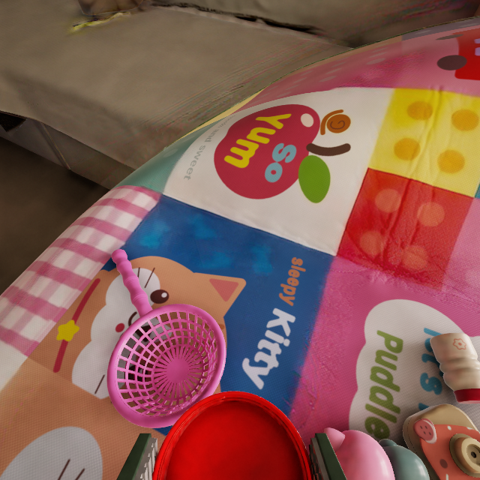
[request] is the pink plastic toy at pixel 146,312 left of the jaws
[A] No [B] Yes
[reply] B
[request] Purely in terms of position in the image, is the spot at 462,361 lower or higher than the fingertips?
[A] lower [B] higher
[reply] B
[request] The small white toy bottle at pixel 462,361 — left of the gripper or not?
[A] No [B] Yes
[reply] A
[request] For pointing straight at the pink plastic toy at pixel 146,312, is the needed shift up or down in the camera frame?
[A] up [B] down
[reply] A
